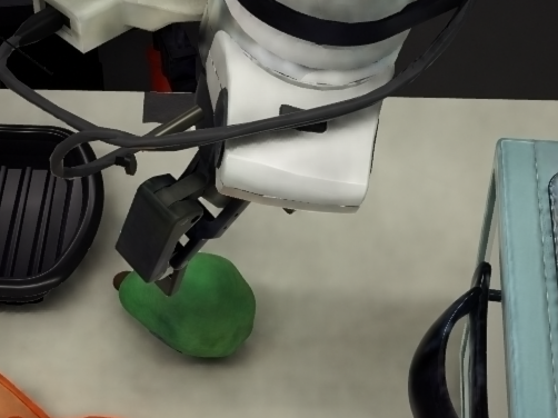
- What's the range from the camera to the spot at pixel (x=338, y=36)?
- 564 mm.
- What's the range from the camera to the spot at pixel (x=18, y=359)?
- 847 mm.
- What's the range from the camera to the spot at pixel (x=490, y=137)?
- 998 mm.
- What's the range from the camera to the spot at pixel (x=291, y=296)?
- 888 mm.
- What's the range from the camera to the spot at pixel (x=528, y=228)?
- 652 mm.
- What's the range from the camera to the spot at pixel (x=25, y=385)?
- 833 mm.
